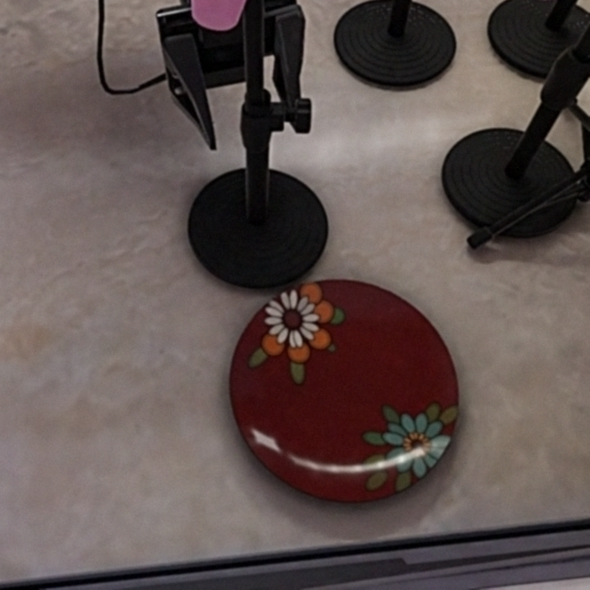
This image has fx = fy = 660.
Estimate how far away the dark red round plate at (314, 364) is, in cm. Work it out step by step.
Real size: about 16.1 cm
Edge pixels: (261, 308), (427, 474)
Size in pixels = sqrt((427 - 261)^2 + (474 - 308)^2) = 235 px
Depth = focal length * real size / size in pixels = 660 * 16.1 / 235 = 45.2 cm
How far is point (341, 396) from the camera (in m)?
0.475
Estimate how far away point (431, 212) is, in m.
0.554
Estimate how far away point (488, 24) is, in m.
0.650
